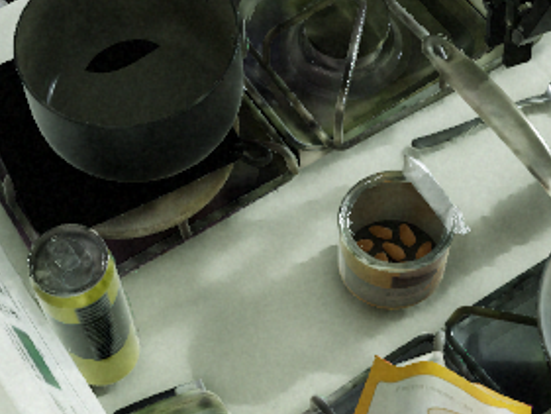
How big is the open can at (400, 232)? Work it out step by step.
Physical size ≈ 9.9 cm
Edge pixels: (343, 278), (448, 196)
Size in pixels = √((448 − 343)² + (278 − 196)²) = 133 px
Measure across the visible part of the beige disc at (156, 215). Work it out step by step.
Physical size ≈ 9.7 cm
Edge pixels: (108, 238), (223, 185)
Size in pixels = √((223 − 108)² + (238 − 185)²) = 127 px
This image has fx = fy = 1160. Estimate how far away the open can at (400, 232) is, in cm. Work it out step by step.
Depth = focal length × physical size ÷ size in pixels = 1160 × 9.9 ÷ 133 = 86.3 cm
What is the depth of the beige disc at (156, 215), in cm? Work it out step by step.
Depth = focal length × physical size ÷ size in pixels = 1160 × 9.7 ÷ 127 = 88.6 cm
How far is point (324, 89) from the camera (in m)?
0.993
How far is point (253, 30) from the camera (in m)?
1.025
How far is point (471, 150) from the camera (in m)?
0.934
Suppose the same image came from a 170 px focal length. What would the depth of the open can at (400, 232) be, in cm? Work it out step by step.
Depth = focal length × physical size ÷ size in pixels = 170 × 9.9 ÷ 133 = 12.7 cm
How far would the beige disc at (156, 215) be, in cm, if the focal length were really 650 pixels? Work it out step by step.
Depth = focal length × physical size ÷ size in pixels = 650 × 9.7 ÷ 127 = 49.6 cm
